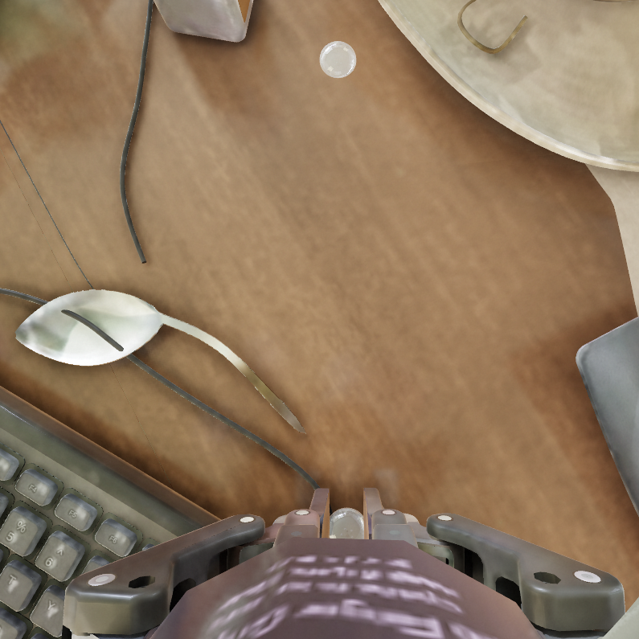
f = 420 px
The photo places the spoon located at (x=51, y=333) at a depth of 21 centimeters.
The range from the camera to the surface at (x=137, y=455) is 20 centimeters.
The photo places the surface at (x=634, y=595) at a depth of 18 centimeters.
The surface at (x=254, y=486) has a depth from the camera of 19 centimeters.
